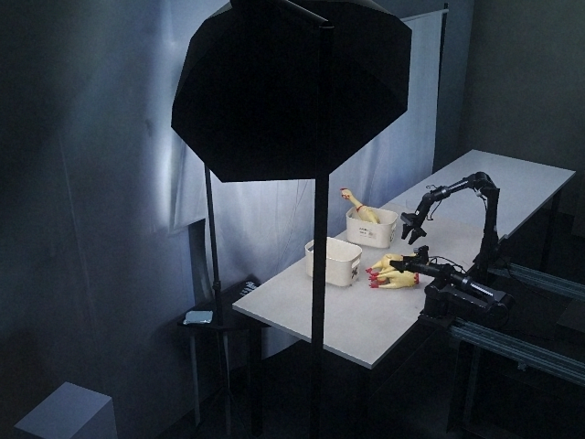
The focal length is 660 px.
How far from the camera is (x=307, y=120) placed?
5.853ft

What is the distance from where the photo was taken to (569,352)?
8.583 feet

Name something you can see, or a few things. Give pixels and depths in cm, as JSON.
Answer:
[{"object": "plastic wrapper", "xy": [205, 317], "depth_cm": 298.0}, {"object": "yellow rubber chicken", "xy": [366, 213], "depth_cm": 340.9}]

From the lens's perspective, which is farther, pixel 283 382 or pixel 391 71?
pixel 283 382

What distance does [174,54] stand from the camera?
264.4 cm

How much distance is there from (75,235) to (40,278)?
0.200 m

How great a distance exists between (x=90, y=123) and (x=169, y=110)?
0.386 metres

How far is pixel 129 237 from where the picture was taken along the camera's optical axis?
2712mm

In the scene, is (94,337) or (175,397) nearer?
(94,337)

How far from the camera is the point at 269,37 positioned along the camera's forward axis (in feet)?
5.841

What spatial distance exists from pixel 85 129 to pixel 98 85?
165 mm

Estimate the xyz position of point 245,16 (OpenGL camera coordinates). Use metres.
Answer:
(-0.125, 0.539, -1.766)

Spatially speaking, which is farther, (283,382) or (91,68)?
(283,382)

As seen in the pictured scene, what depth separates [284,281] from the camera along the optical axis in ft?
10.075

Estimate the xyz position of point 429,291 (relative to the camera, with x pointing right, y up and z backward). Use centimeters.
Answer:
(55.7, -29.2, -270.2)

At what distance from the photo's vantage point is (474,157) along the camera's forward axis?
4.617 metres

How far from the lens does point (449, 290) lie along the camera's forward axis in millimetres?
2687

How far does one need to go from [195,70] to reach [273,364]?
2.190m
